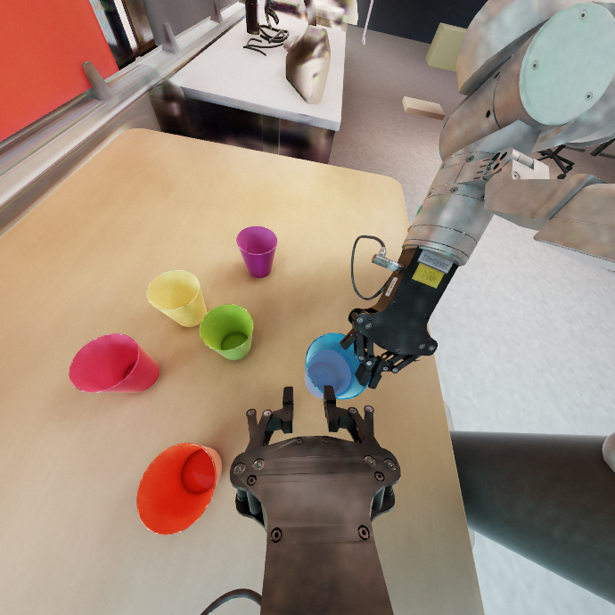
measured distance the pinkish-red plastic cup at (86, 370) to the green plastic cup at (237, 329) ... 0.200 metres
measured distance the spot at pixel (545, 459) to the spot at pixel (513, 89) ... 0.396 metres
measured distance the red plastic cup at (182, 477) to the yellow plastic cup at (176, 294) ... 0.277 metres
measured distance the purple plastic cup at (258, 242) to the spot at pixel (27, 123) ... 0.608 metres
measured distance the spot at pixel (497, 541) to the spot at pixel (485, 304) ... 1.579 metres
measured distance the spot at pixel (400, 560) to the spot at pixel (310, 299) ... 0.404 metres
